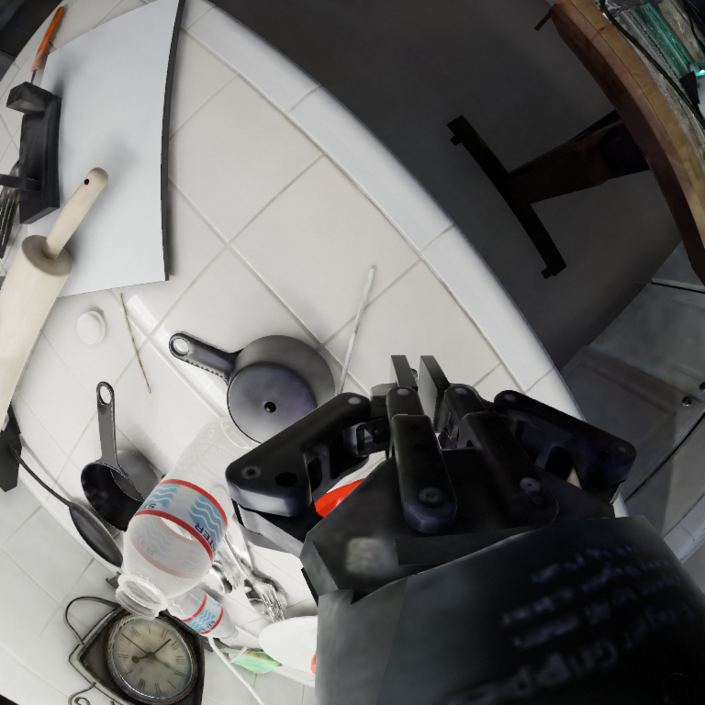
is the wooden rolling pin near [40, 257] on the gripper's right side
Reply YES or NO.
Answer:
NO
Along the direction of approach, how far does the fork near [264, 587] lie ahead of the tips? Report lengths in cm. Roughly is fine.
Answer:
Around 6 centimetres to go.
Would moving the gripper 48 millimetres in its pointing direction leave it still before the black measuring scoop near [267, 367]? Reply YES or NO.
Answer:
YES
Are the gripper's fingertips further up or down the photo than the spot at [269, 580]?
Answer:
The gripper's fingertips are further up in the photo.
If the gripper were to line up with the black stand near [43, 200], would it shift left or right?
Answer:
Left for the black stand near [43, 200].
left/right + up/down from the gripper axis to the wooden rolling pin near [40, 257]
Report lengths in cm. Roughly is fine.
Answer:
The gripper should go 29 centimetres left and 7 centimetres up.
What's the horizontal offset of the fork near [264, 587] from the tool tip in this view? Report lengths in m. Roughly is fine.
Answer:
0.14 metres left.
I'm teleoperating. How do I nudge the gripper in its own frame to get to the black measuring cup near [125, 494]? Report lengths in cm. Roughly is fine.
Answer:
The fingertips will meet the black measuring cup near [125, 494] after a gripper-frame move of 29 centimetres left, 20 centimetres down and 8 centimetres forward.
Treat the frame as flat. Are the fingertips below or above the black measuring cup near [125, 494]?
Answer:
In the frame, the fingertips are above the black measuring cup near [125, 494].
